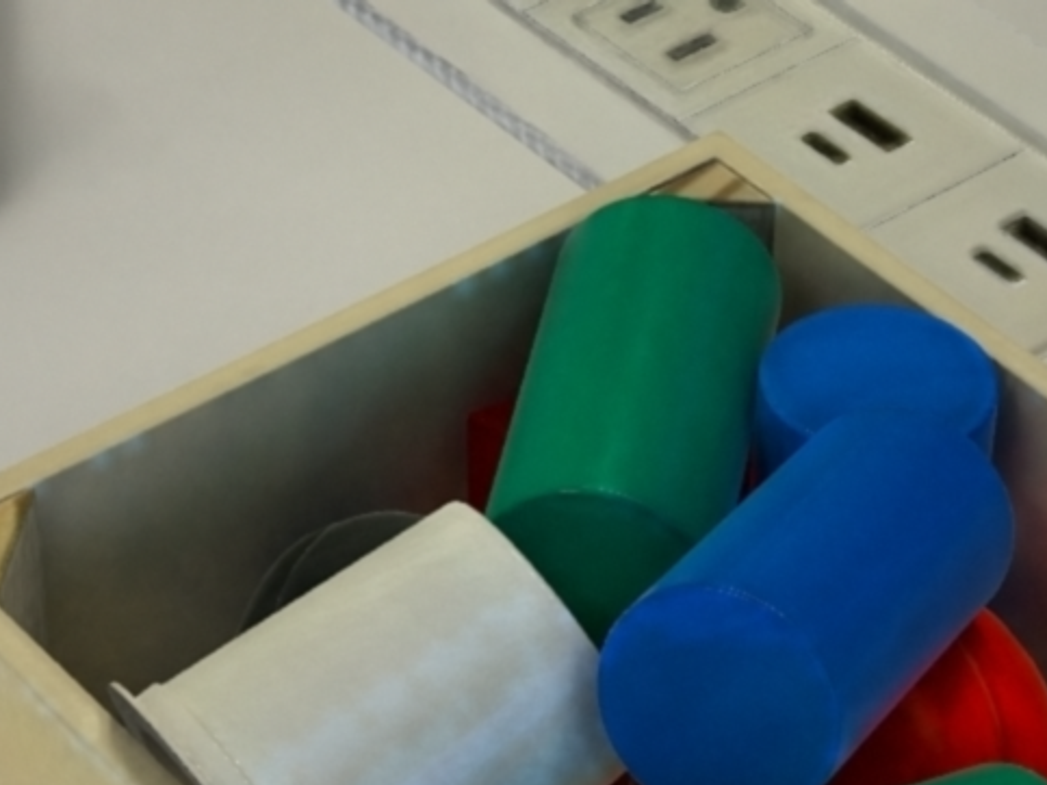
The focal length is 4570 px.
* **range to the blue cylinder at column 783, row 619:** 49.4cm
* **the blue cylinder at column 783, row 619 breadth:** 2.8cm
